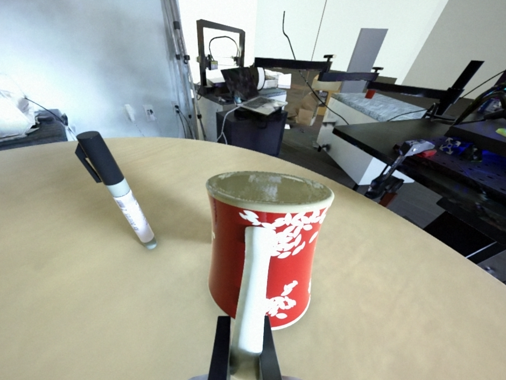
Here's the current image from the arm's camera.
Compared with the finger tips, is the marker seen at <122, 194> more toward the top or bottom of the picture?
Top.

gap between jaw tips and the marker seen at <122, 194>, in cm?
Approximately 13.3 cm.

